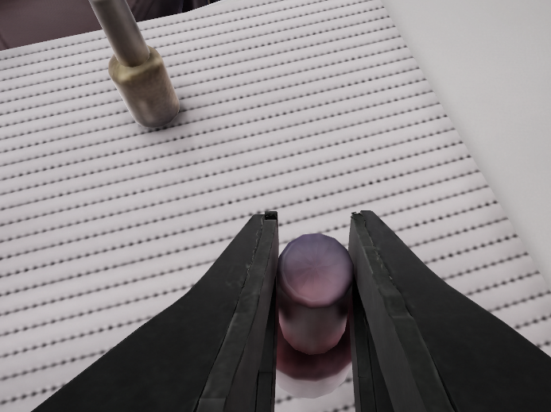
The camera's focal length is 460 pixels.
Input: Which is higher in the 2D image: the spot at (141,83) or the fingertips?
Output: The spot at (141,83).
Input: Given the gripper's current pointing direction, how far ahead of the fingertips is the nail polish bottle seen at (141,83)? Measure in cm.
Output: Roughly 13.5 cm.
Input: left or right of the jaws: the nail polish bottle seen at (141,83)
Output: Left.
